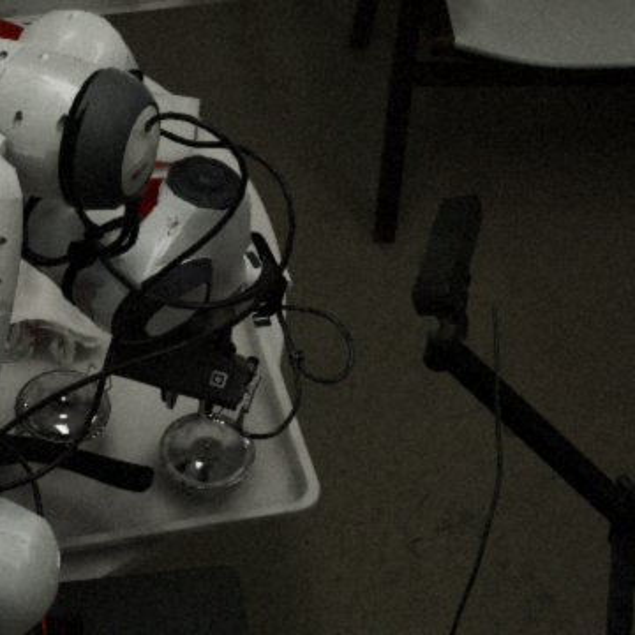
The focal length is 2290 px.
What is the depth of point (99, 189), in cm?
164.3
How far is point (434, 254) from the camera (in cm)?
197.4
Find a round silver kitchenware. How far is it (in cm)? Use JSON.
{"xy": [217, 463], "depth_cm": 235.2}
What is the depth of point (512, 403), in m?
2.010
